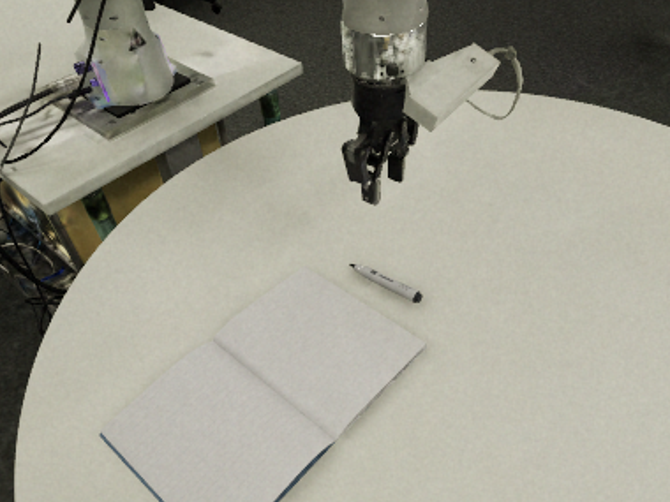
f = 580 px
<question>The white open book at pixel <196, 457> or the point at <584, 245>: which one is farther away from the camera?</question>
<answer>the point at <584, 245></answer>
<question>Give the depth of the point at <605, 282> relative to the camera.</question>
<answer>roughly 810 mm</answer>
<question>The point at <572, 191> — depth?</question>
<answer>roughly 957 mm</answer>
